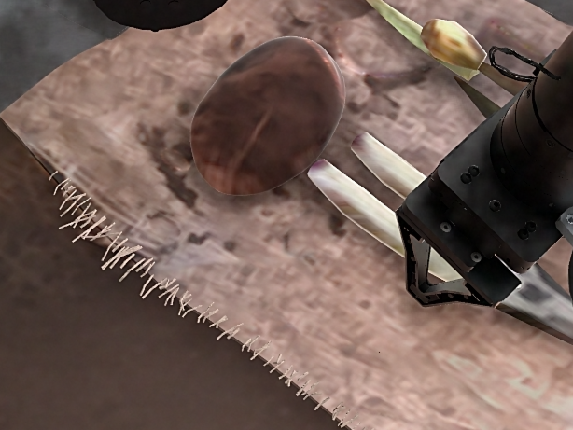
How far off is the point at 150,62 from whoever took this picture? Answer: Around 198 cm.
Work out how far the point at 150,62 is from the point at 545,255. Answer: Around 23 cm.
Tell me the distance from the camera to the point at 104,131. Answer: Around 195 cm.
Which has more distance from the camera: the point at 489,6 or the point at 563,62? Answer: The point at 489,6.
